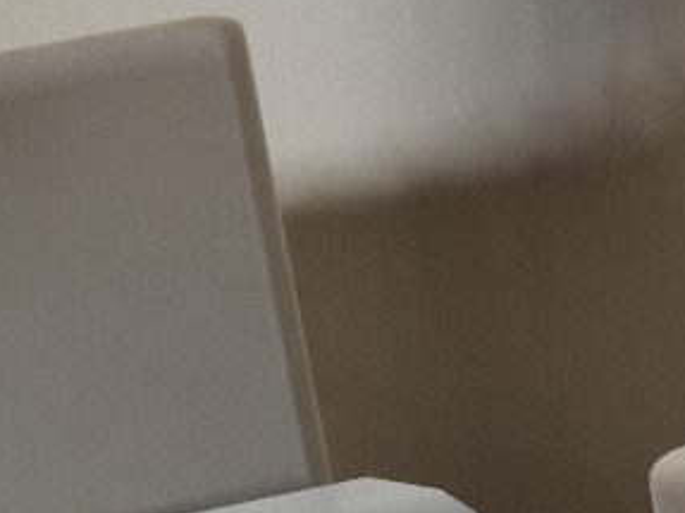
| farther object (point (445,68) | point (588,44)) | point (445,68) |
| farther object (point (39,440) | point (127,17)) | point (127,17) |
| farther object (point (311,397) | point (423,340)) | point (423,340) |
